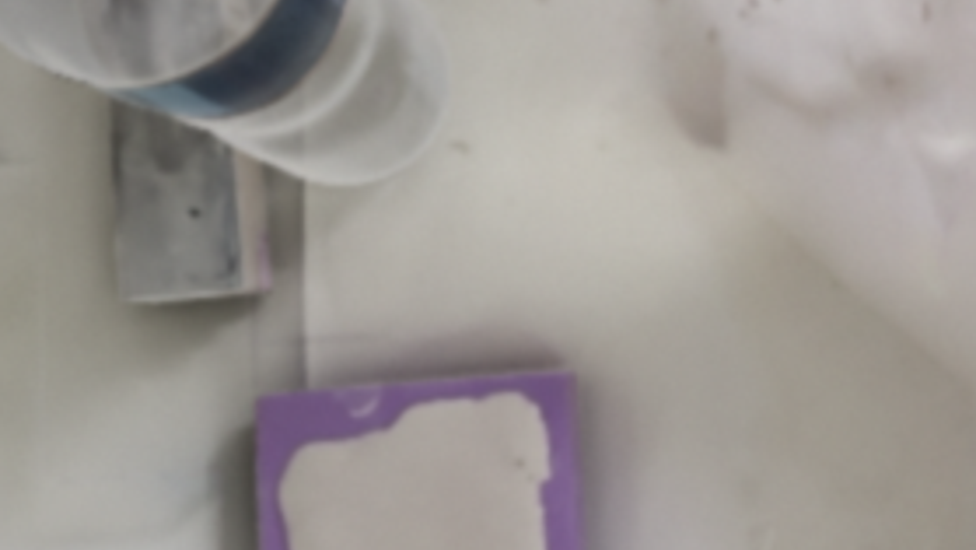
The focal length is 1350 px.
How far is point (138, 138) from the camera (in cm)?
38.7
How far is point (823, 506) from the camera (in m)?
0.40
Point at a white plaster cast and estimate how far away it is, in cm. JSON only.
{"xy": [369, 534], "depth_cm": 38.1}
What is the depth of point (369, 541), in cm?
38.1
